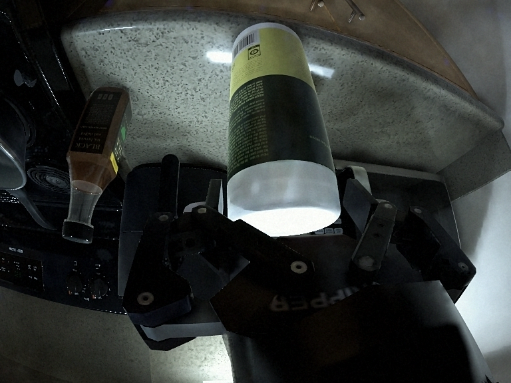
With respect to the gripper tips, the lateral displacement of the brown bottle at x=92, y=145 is 21.1 centimeters left.
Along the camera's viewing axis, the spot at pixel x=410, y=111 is 35.5 centimeters out.
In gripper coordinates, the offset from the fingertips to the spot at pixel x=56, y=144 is 35.1 centimeters left, 0.3 centimeters up and 18.3 centimeters forward.
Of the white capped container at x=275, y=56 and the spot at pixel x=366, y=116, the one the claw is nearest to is the white capped container at x=275, y=56.
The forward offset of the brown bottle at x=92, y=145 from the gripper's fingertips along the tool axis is 9.8 centimeters.
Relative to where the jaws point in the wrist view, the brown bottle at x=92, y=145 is 1.3 centimeters up.
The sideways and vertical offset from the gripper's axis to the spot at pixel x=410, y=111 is 26.9 centimeters right and 3.9 centimeters up.
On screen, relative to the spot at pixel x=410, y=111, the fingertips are lower.
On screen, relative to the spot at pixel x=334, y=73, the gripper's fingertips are lower.
